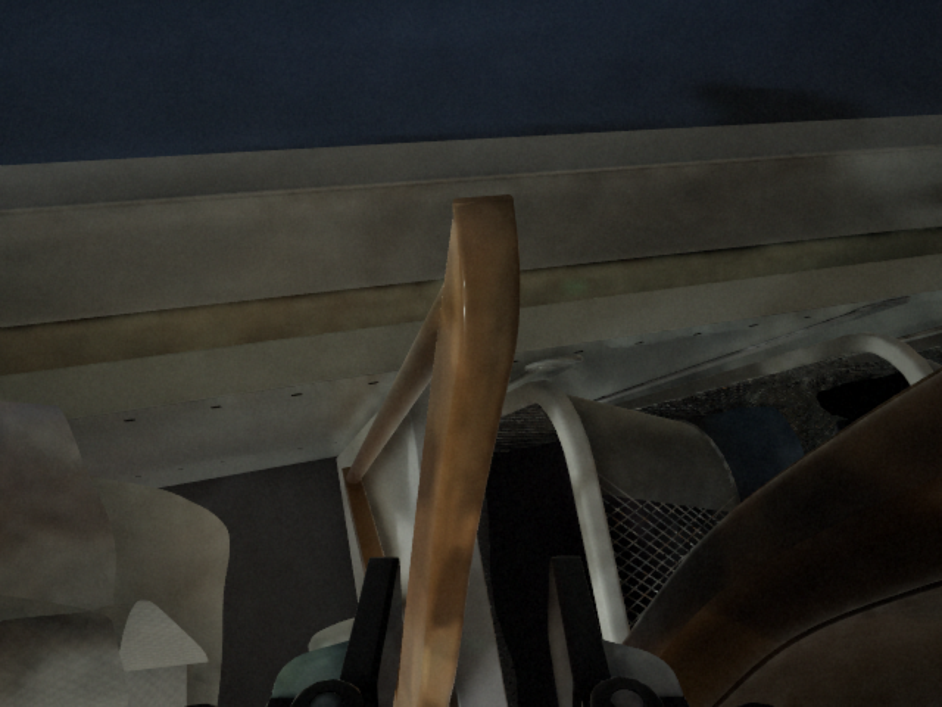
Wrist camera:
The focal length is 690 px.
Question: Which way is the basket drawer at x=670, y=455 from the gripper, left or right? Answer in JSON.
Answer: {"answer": "right"}

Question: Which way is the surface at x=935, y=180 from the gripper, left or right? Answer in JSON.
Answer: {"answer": "right"}

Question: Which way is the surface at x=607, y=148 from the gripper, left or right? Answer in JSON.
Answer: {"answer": "right"}

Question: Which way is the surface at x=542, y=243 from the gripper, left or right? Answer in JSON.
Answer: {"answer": "right"}

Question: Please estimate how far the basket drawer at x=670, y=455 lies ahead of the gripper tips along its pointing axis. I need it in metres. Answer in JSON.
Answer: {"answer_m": 0.160}

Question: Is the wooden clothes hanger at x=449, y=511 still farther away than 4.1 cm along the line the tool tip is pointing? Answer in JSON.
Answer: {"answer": false}

